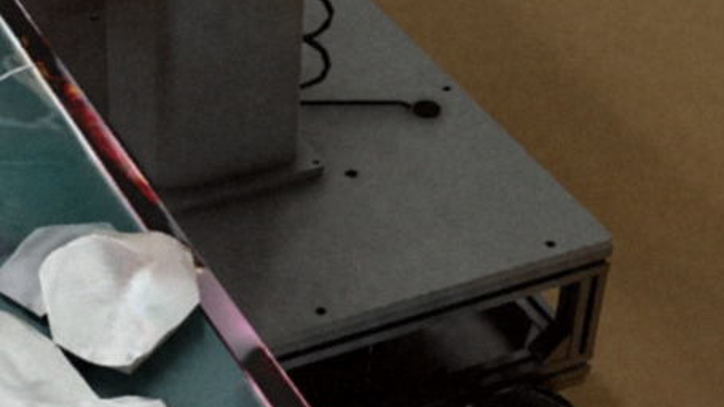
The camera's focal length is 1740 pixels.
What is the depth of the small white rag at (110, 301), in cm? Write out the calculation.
Real size ~ 7.1 cm
Edges: (48, 315), (197, 283)
Apparent size = sqrt((197 - 48)**2 + (315 - 283)**2) = 152 px
Depth = focal length * real size / apparent size = 1740 * 7.1 / 152 = 81.3 cm
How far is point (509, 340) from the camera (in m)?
1.694
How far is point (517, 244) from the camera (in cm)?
154.6
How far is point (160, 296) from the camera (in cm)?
79.7
